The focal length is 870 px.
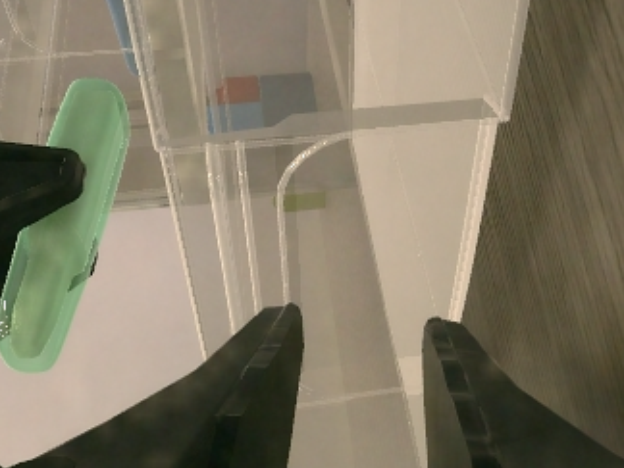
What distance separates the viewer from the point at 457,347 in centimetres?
12.9

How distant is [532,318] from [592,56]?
2.38 inches

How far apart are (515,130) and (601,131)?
1.65 inches

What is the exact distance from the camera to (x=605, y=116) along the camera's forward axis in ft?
0.397

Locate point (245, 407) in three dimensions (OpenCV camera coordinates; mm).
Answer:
(-7, 20, 100)

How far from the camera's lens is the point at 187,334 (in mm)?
717

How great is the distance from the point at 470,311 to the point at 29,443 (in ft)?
1.785

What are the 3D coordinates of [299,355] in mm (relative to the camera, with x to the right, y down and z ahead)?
(-2, 20, 149)

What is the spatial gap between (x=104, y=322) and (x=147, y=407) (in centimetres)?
64.0

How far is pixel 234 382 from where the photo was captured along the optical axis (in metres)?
0.108

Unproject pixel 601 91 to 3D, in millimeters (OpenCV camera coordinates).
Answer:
(42, -20, 121)

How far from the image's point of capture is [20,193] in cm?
21.3

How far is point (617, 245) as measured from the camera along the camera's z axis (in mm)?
122

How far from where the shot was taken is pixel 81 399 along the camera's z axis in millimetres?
695

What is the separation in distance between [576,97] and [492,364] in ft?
0.144

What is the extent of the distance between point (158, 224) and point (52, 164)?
21.14 inches

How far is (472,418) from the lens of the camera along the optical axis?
9.8 cm

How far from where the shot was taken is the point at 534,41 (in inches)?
5.82
